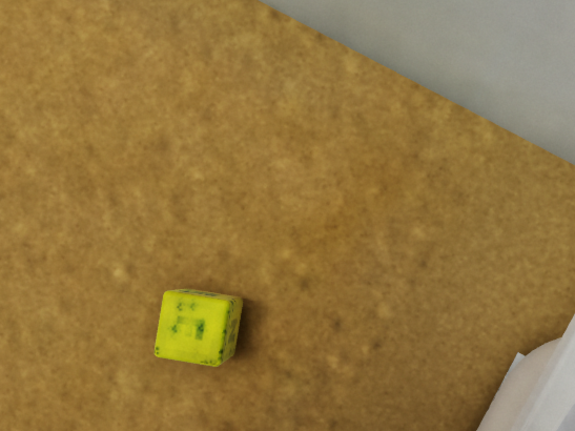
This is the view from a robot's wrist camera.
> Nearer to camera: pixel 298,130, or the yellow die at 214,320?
The yellow die at 214,320
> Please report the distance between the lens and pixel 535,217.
281mm
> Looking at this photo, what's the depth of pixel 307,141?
305mm
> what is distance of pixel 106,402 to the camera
302mm
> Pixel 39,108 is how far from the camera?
329mm
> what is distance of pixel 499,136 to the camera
290mm
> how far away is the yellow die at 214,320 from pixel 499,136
199mm
